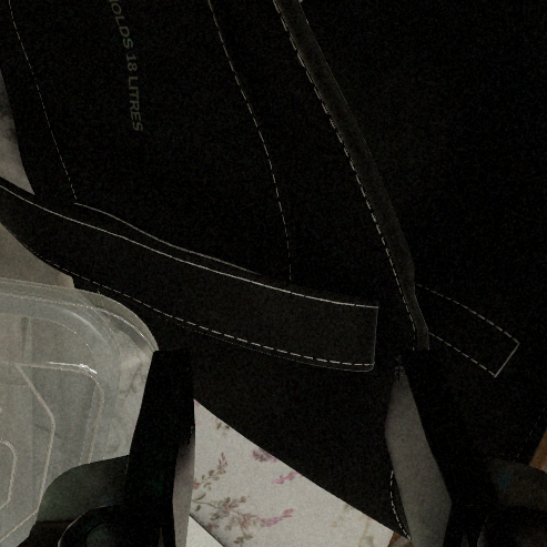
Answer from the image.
**The spot at (243, 12) is how far from the camera? In centimeters, please.**
about 23.0 cm

**distance left right from fingers to the spot at (312, 261)? In centimeters, please.**
2.4 cm to the right

**does the gripper's pointing line pass within 3 cm of the spot at (243, 12)**
no

**Which way is the spot at (480, 260), left or right of the gripper jaws?**
right

